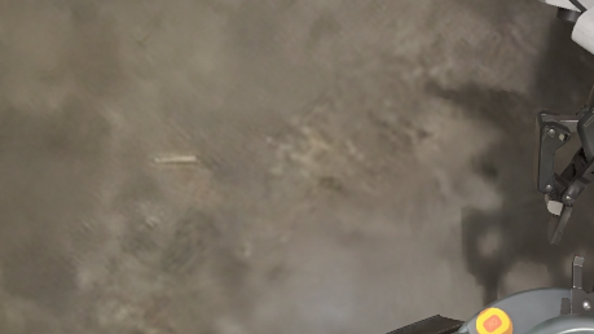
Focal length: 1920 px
From the lens, the point at column 493, row 281 is about 189 centimeters away.
The point at column 242, row 69 has a depth from the camera of 190 centimeters.
The z-distance from the camera to the point at column 343, row 35 is 194 centimeters.
The point at column 440, row 242 is at a depth of 189 centimeters.
Seen from the camera, the point at column 9, row 241 lies at a depth of 178 centimeters.
Seen from the camera, the point at column 16, row 158 lies at a depth of 181 centimeters.
In this image, the depth of the point at column 467, row 197 is roughly 191 centimeters.
The point at column 242, row 69 and the point at column 440, row 242 sit about 26 centimeters from each other.
